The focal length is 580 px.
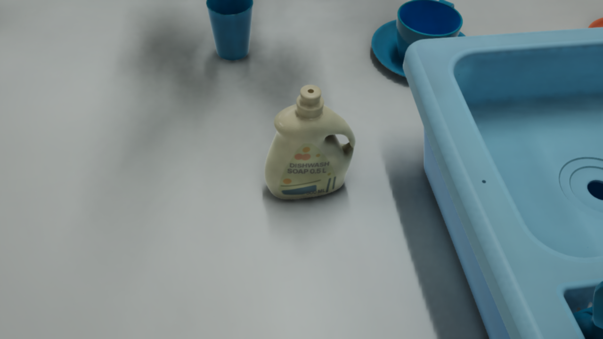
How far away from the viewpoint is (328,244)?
40.8 cm

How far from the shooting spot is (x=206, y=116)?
1.609 ft

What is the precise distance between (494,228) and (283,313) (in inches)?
5.72

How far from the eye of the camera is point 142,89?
511 mm

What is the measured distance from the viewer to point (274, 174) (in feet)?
1.351

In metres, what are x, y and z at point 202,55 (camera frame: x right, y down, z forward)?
(-0.093, -0.108, 0.546)

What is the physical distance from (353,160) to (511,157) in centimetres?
11.9

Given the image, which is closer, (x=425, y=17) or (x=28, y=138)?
(x=28, y=138)

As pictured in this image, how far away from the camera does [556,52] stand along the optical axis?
0.414 m

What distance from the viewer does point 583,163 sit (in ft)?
1.371

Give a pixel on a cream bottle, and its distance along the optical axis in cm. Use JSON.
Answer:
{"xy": [293, 152], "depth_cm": 39.3}

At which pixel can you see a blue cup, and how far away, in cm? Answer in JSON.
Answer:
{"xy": [229, 12], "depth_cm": 53.9}

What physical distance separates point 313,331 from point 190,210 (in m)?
0.129

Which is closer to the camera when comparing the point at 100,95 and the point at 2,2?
the point at 100,95

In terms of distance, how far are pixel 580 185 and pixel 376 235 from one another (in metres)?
0.146

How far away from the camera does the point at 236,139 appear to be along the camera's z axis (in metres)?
0.474

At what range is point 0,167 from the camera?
44.4cm

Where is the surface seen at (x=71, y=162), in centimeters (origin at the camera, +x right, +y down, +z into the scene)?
(-17.8, -0.5, 45.0)

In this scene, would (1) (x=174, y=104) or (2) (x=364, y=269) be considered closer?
(2) (x=364, y=269)
